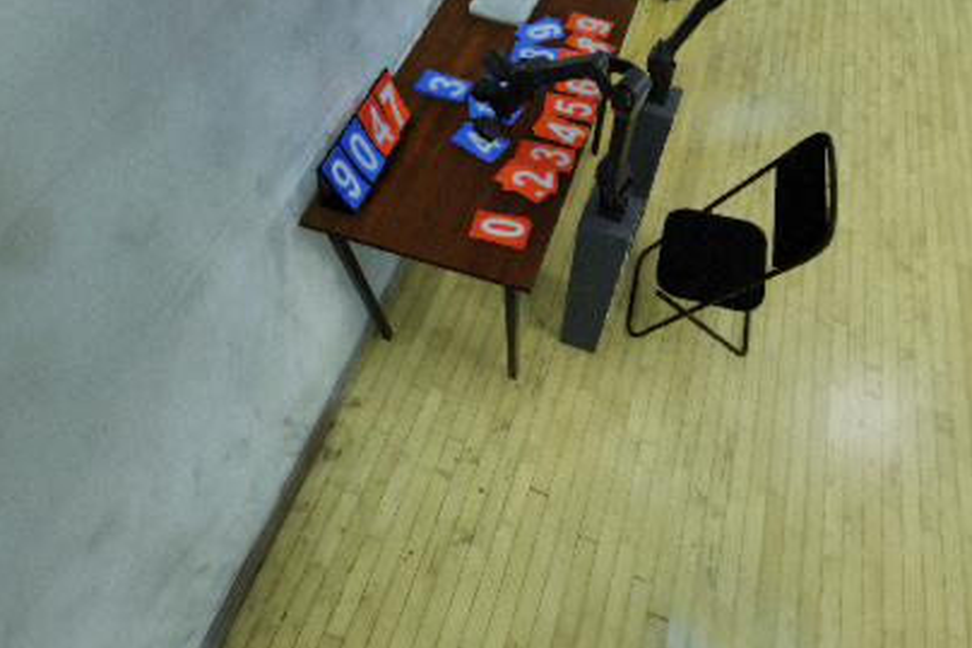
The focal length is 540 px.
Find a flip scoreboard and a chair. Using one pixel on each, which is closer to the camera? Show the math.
Flip scoreboard: pixel (381, 133), depth ≈ 140.5 cm
Chair: pixel (737, 280), depth ≈ 178.1 cm
Comparison: 140.5 < 178.1
Closer to the camera: flip scoreboard
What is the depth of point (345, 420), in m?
1.842
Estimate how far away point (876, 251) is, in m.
2.320
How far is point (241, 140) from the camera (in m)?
1.121
